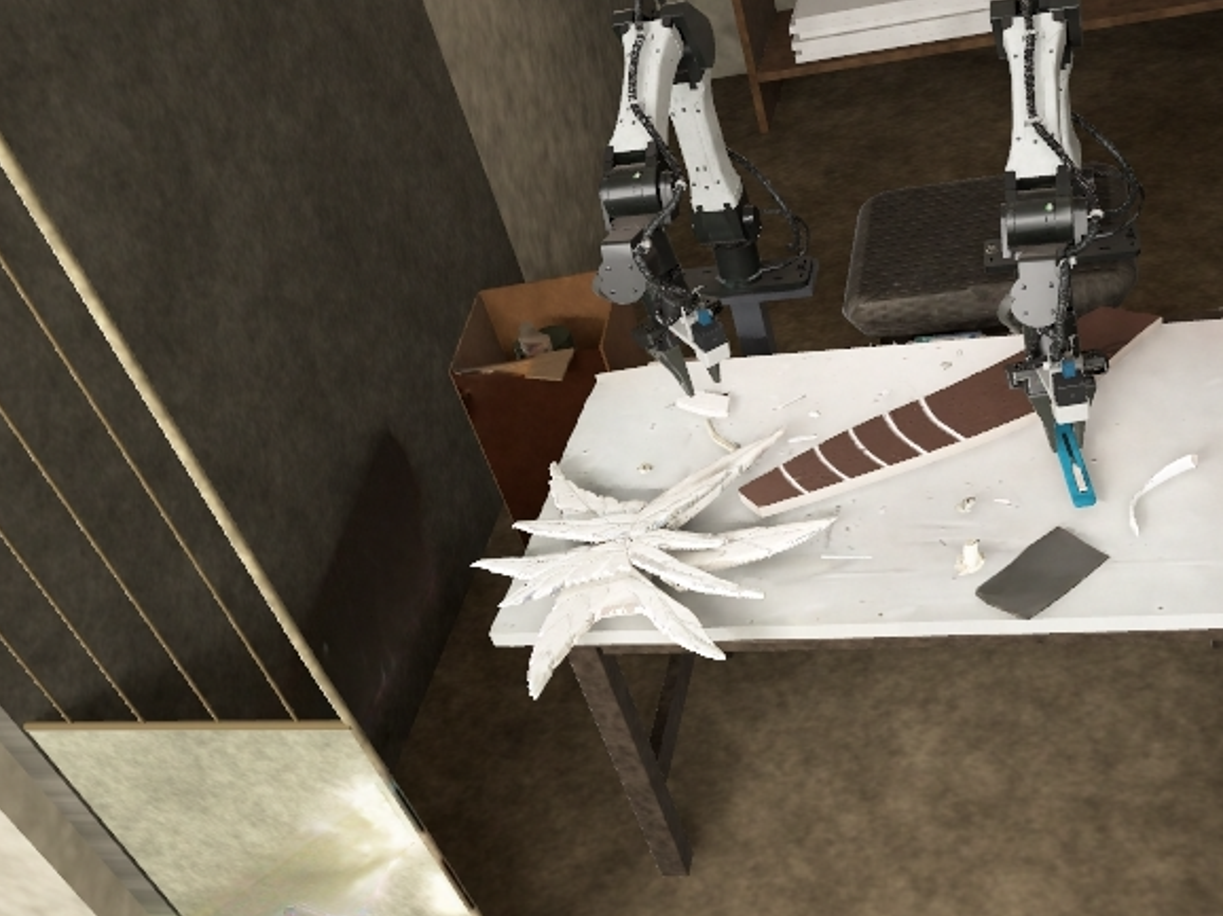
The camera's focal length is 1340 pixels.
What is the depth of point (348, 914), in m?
1.54
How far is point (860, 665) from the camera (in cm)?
204.4
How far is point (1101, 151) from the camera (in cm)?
301.6
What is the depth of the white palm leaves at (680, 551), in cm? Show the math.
True size ≈ 34.2 cm
Edges: (527, 583), (833, 521)
Size in the image = sqrt((833 - 527)^2 + (583 - 521)^2) = 312 px
Distance = focal length * true size / size in the image = 1340 * 34.2 / 312 = 146.9 cm
